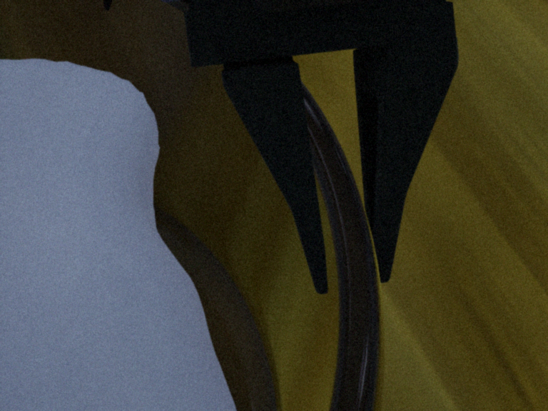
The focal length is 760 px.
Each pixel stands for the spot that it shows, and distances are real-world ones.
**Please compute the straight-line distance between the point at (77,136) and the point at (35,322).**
81 mm

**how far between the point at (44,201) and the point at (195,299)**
72 mm

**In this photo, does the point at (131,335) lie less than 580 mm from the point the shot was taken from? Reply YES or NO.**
YES

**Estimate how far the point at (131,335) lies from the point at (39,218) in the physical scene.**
61 mm

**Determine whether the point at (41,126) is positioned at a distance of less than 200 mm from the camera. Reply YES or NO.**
NO

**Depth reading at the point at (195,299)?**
308 mm

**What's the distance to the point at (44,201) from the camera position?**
304 mm

